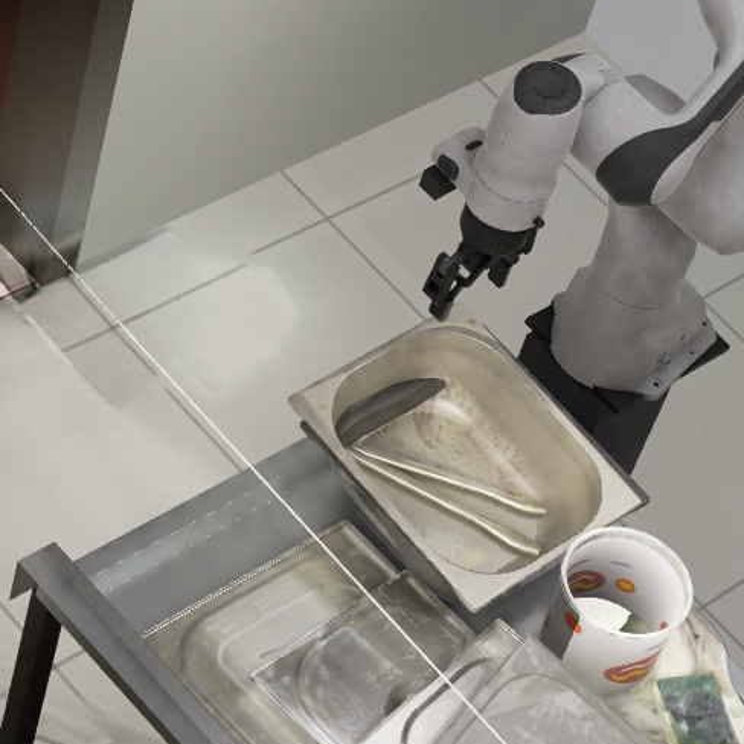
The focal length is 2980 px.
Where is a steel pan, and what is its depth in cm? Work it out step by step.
Position in the image: (497, 416)
Opposite edges: (374, 349), (557, 557)
Size in the image = √((557 - 374)² + (557 - 349)²) = 277 px
Real size ≈ 32.3 cm
Depth = focal length × real size / size in the image = 2980 × 32.3 / 277 = 347.5 cm
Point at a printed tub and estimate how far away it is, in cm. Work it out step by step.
Position in the image: (583, 618)
Opposite edges: (560, 571), (666, 641)
Size in the image = √((666 - 560)² + (641 - 571)²) = 127 px
Real size ≈ 14.3 cm
Depth = focal length × real size / size in the image = 2980 × 14.3 / 127 = 335.5 cm
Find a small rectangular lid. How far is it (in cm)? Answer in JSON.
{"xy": [323, 694], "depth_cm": 316.8}
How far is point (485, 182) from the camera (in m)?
3.071
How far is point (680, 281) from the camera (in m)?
3.543
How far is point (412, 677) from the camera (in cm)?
323.6
